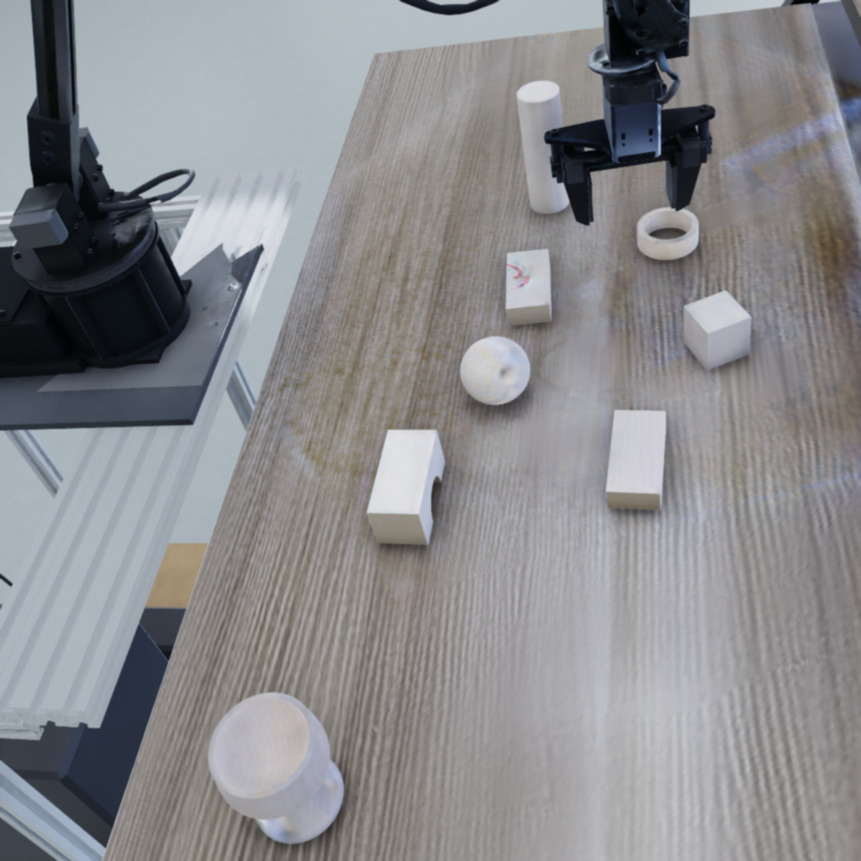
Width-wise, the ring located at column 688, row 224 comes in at 4.1 cm.
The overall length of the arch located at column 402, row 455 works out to 6.7 cm.
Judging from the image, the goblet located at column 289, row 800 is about 7.2 cm long.
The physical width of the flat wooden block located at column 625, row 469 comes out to 3.0 cm.
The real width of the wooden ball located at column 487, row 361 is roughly 4.2 cm.
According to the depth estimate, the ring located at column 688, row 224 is 67.4 cm from the camera.
